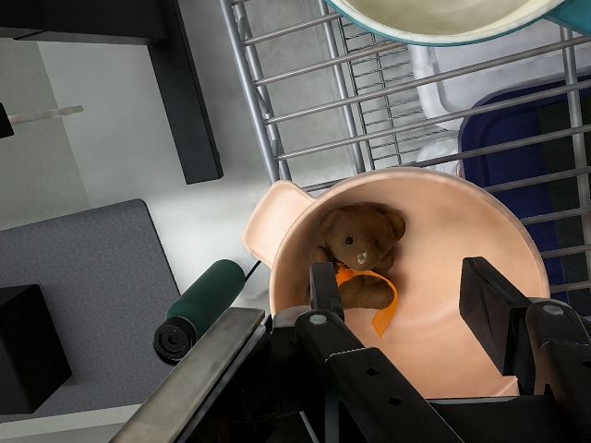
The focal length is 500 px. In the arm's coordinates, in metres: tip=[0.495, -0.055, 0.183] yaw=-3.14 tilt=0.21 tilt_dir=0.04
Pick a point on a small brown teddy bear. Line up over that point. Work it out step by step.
Small brown teddy bear: at (363, 255)
Going straight down, the gripper lands at: (396, 208)
Gap right in the picture ≈ -0.015 m
Gap up in the picture ≈ -0.012 m
Picture right, in the arm's axes = (cos(yaw), sin(yaw)) = (cos(-3.14), sin(-3.14)) = (-1.000, -0.002)
Picture up, in the arm's axes = (-sin(yaw), cos(yaw)) = (0.002, -1.000)
Move = gap right × picture right + gap up × picture up = -0.015 × (-1.000, -0.002) + (-0.012) × (0.002, -1.000) = (0.015, 0.012) m
New position = tip + move = (0.495, -0.055) + (0.015, 0.012) = (0.510, -0.043) m
Length of the move = √(0.015² + 0.012²) = 0.019 m
Lined up before moving (within 0.02 m)? 0.019 < 0.02, so yes
